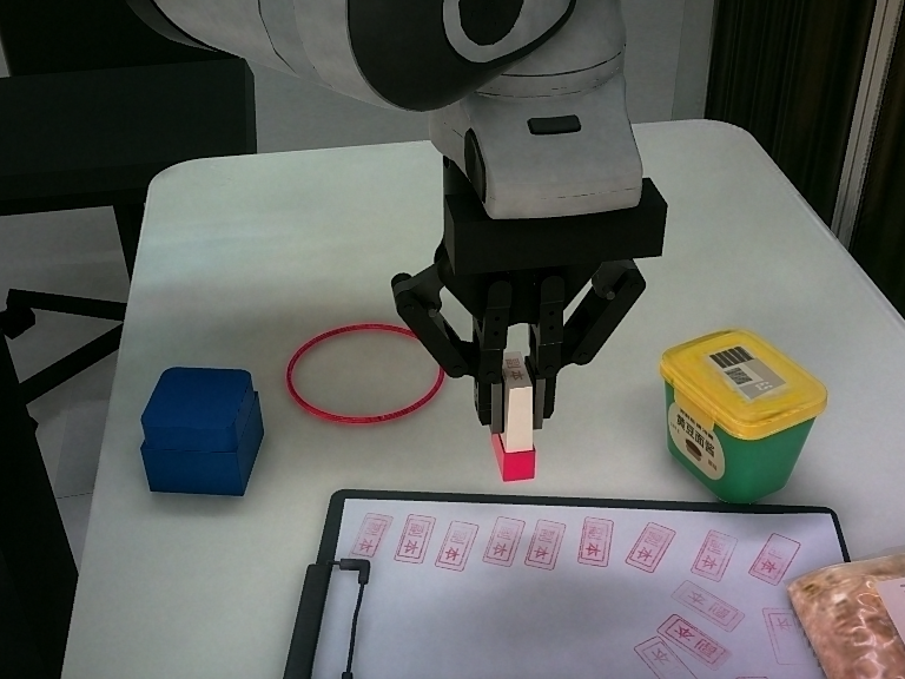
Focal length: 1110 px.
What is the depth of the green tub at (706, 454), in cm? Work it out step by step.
Actual size ≈ 8.1 cm
Edge pixels: (666, 434), (795, 465)
Size in pixels = sqrt((795 - 666)^2 + (465 - 434)^2) = 133 px
Depth = focal length * actual size / size in pixels = 1110 * 8.1 / 133 = 67.6 cm
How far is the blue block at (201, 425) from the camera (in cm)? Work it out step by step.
Actual size ≈ 8.2 cm
Edge pixels: (199, 493), (204, 367)
Size in pixels = sqrt((204 - 199)^2 + (493 - 367)^2) = 126 px
Depth = focal length * actual size / size in pixels = 1110 * 8.2 / 126 = 72.2 cm
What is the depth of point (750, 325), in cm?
84.9
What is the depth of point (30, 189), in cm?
167.8
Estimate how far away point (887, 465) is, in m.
0.721
